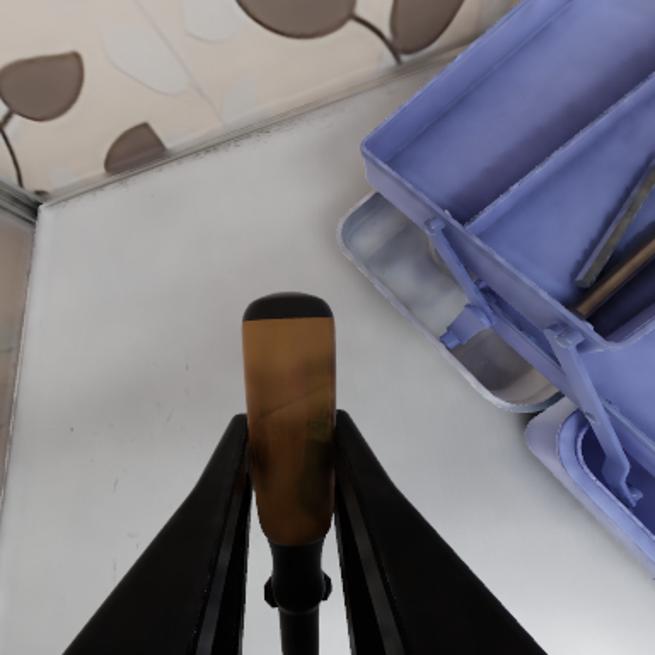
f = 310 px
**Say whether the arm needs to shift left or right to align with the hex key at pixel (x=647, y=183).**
Going by the photo, right.

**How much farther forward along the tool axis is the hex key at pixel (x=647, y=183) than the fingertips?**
Roughly 6 cm ahead of the tips.

